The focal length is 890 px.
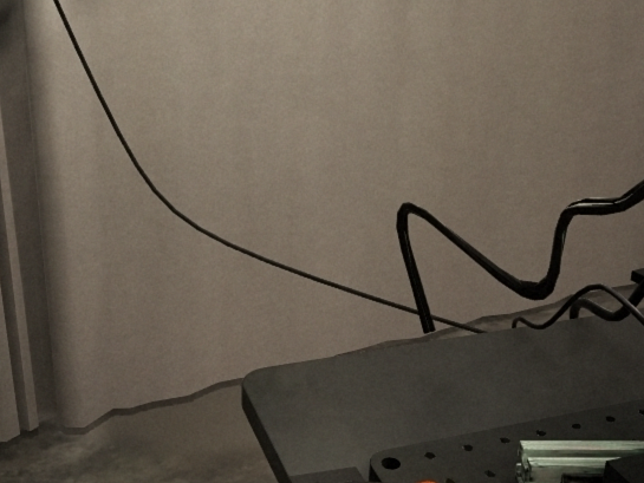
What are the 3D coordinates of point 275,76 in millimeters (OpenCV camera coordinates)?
(-113, -406, 2166)

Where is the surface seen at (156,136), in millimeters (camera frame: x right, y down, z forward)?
(-386, -245, 2055)

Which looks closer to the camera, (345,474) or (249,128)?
(345,474)

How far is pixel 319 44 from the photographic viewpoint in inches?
85.78

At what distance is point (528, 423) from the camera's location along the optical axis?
567 millimetres

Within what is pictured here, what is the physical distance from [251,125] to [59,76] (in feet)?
1.648

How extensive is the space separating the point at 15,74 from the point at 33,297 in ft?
1.790

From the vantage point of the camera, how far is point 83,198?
6.580 ft

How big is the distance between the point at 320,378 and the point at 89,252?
1.528m

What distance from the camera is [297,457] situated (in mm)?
552

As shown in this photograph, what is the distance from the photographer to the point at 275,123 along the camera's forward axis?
2212 mm

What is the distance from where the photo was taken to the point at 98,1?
1881 mm

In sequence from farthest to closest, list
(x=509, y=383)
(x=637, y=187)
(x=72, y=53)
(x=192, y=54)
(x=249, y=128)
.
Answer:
(x=249, y=128)
(x=192, y=54)
(x=72, y=53)
(x=509, y=383)
(x=637, y=187)

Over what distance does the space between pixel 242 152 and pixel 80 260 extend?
18.65 inches

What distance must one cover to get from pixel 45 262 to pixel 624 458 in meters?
1.757

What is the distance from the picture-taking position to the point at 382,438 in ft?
1.882

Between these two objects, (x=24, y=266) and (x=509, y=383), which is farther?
(x=24, y=266)

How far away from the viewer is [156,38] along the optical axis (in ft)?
6.466

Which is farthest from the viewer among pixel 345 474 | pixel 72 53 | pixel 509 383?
pixel 72 53

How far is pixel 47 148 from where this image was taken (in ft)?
6.257

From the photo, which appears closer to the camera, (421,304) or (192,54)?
(421,304)

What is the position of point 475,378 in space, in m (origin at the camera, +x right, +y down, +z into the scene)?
(0.110, 0.098, 0.644)

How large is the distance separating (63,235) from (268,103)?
0.592 m
